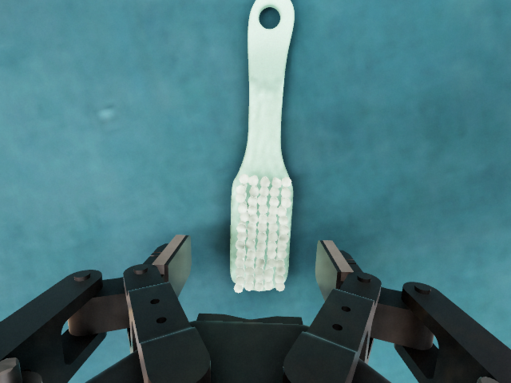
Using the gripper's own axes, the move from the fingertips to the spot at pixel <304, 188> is 29 millimeters to the right, 32 millimeters up and 21 millimeters forward.
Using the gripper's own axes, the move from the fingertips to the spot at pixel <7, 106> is 139 millimeters to the left, 78 millimeters up and 24 millimeters forward.
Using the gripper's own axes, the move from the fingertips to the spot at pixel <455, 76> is 106 millimeters to the right, 92 millimeters up and 20 millimeters forward.
